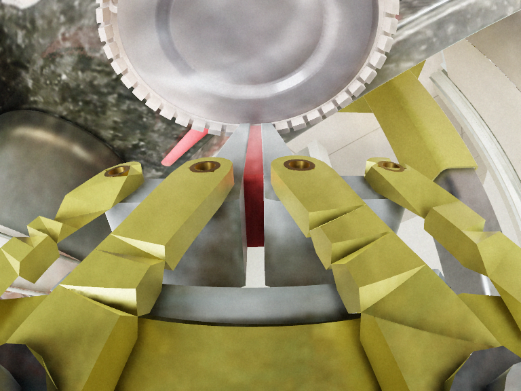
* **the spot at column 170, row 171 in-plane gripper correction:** left by 7 centimeters / down by 3 centimeters
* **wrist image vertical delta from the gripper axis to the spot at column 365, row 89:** up by 3 centimeters
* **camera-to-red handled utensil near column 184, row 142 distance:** 14 centimeters
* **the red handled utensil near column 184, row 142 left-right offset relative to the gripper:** left by 5 centimeters
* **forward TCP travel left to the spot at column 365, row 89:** 1 centimeter
